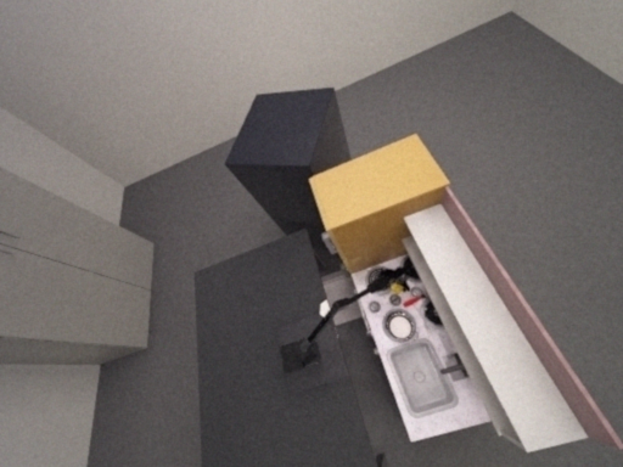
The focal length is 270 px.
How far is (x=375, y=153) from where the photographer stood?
945mm

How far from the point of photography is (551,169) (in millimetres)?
1720

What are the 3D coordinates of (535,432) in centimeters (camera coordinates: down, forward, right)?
(45.3, 61.0, 51.1)

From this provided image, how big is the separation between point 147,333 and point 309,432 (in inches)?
61.06

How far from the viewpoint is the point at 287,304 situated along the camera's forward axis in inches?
51.47

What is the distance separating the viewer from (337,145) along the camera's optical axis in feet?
4.468

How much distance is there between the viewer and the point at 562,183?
65.56 inches

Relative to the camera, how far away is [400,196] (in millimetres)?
844

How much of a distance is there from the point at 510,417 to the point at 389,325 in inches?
20.22

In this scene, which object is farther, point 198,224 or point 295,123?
point 198,224

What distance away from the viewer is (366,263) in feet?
3.968

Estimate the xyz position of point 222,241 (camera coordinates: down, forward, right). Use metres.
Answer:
(0.066, 2.251, -0.751)

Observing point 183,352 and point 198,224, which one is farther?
point 198,224

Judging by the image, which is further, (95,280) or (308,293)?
(95,280)

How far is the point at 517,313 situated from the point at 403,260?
0.564 metres

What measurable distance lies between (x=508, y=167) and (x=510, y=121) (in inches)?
16.51

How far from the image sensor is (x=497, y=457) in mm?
1230

